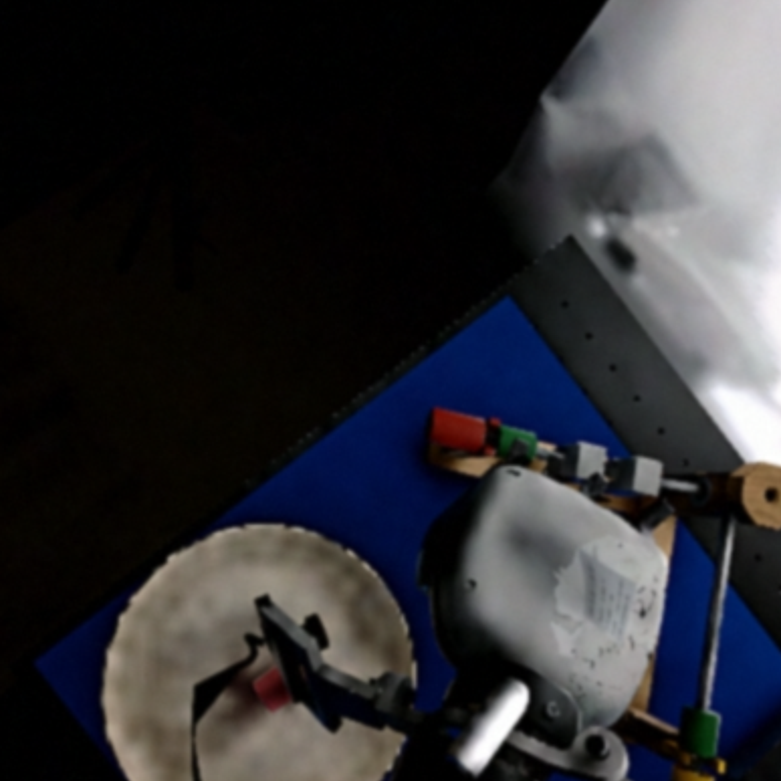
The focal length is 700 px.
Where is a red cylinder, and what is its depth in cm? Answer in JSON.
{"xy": [449, 424], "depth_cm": 41.1}
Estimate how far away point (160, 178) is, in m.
1.105
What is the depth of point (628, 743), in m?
0.496
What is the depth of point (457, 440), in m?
0.414
